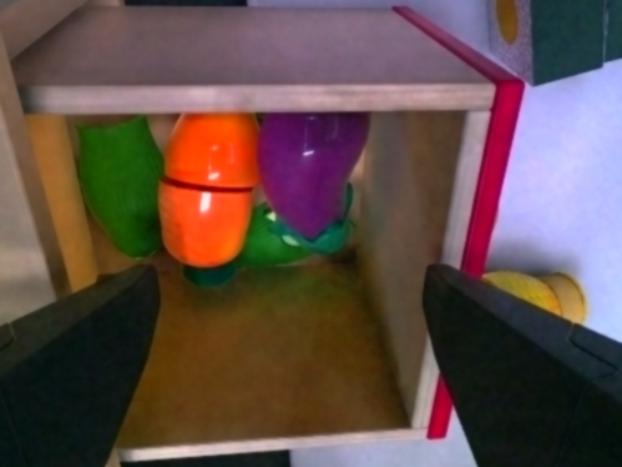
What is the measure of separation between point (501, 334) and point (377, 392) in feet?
0.355

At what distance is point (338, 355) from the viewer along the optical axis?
0.644 feet

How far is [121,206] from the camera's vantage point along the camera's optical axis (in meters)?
0.201

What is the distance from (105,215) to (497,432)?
0.164 m

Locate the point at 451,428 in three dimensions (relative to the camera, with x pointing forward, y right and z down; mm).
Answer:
(317, 79, 109)

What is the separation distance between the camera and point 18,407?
65mm

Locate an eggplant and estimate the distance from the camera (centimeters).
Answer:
(323, 156), 16.1 centimeters

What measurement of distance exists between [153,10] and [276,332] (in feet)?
0.388

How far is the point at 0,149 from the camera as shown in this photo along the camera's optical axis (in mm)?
95

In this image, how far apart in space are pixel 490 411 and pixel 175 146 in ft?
0.415

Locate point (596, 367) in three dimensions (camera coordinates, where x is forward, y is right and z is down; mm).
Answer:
(67, 34, 16)

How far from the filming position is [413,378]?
167 millimetres

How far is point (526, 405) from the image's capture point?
0.077m

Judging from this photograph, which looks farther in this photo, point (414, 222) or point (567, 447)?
point (414, 222)

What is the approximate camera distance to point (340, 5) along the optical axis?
185 millimetres

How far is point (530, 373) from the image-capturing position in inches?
2.95

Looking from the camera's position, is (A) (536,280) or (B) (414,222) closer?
(B) (414,222)

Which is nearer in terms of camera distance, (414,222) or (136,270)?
(136,270)
